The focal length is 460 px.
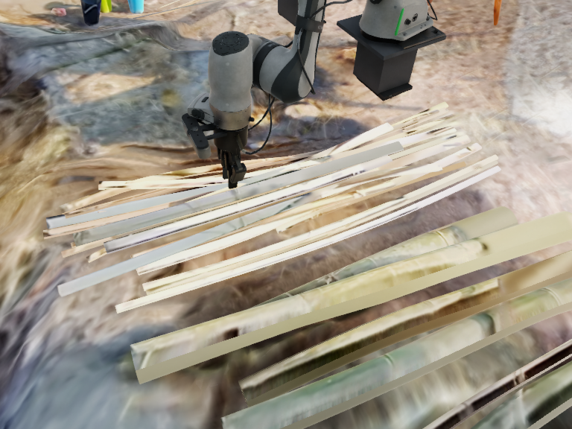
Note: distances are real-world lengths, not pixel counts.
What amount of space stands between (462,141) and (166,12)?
4.002 ft

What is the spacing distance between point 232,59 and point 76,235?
48.6 cm

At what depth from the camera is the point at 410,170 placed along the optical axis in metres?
1.224

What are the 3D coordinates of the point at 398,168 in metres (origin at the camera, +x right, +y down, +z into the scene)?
(0.297, -0.121, 1.224)

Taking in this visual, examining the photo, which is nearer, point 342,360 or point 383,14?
point 342,360

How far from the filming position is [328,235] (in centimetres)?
110.6

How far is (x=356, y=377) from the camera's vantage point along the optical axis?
83.8 centimetres

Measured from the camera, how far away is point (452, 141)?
131.5cm

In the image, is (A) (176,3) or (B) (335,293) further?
(A) (176,3)

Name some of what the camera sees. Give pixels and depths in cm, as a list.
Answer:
- loose split bamboo strip [182,172]: 113.8 cm
- pale strip [113,211]: 104.1 cm
- single bamboo strip [164,215]: 103.5 cm
- green bamboo pole [408,368]: 85.3 cm

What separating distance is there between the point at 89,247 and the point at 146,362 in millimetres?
317

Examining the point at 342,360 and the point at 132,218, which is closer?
the point at 342,360

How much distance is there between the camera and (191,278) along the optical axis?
0.970 meters

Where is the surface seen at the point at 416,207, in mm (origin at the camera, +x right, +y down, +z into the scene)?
(333, -18, 1177)

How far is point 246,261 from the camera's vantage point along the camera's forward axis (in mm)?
1020

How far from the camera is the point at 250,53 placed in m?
0.869

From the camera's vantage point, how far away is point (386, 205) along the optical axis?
3.866 ft

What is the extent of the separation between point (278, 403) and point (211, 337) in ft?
0.546
